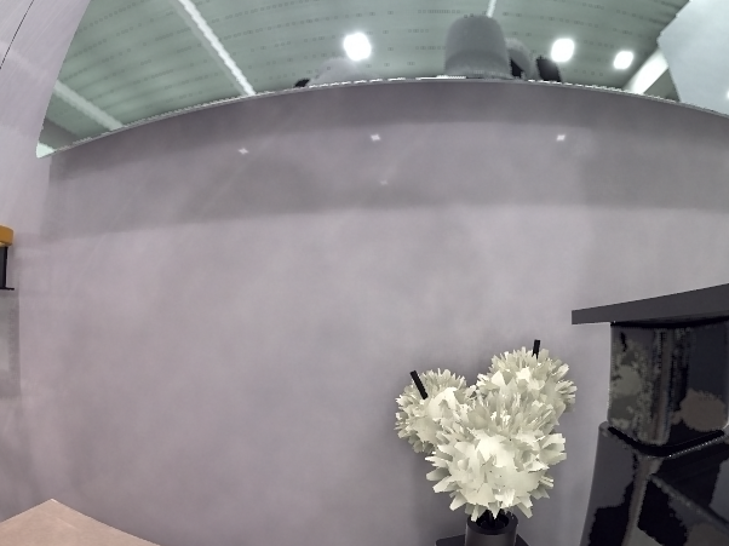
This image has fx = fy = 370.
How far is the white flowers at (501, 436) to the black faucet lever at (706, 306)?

About 7.0 centimetres, straight-line.

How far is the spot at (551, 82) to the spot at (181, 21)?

About 24.2 centimetres, straight-line.

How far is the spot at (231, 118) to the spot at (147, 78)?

About 7.3 centimetres, straight-line.

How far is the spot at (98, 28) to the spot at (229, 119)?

About 18.6 centimetres, straight-line.

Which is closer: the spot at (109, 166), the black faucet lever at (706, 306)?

Looks like the black faucet lever at (706, 306).

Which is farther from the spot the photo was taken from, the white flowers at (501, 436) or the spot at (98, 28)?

Farther: the spot at (98, 28)

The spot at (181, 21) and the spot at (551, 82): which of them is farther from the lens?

The spot at (181, 21) is further.

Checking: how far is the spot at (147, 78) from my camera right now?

Depth: 19.2 centimetres.

